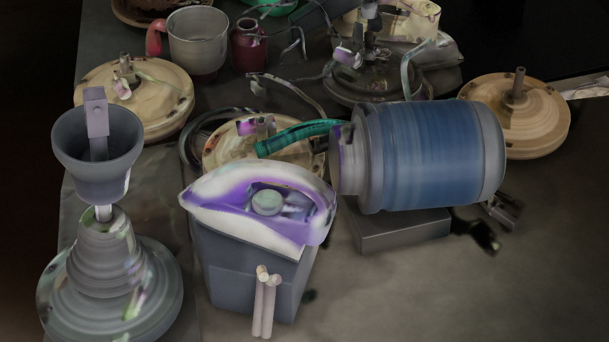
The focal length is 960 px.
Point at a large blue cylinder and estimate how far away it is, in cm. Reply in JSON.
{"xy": [398, 180], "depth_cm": 130.5}
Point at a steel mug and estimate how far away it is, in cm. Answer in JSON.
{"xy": [195, 50], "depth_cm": 160.6}
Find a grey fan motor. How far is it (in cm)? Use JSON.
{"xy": [110, 271], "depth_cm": 119.9}
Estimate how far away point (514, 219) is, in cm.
140.8
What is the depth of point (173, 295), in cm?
127.0
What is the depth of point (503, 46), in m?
2.628
